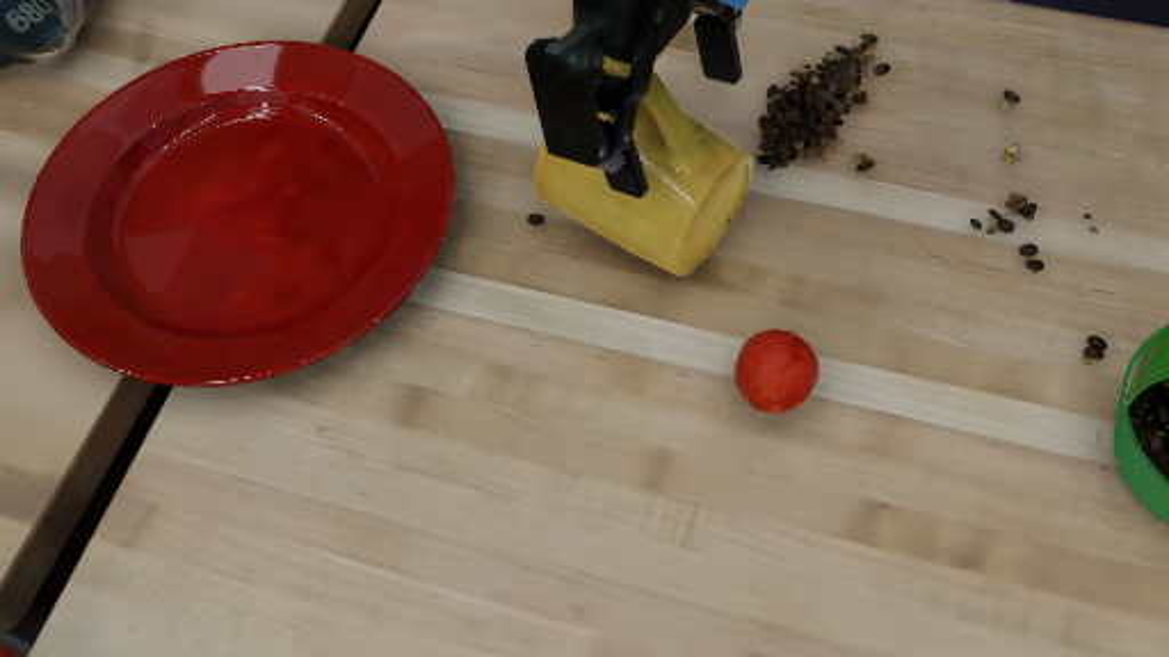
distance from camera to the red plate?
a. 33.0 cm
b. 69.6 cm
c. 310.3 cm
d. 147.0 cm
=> b
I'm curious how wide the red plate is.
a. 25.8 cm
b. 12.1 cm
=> a
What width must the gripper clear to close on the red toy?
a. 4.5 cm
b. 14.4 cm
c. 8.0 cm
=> a
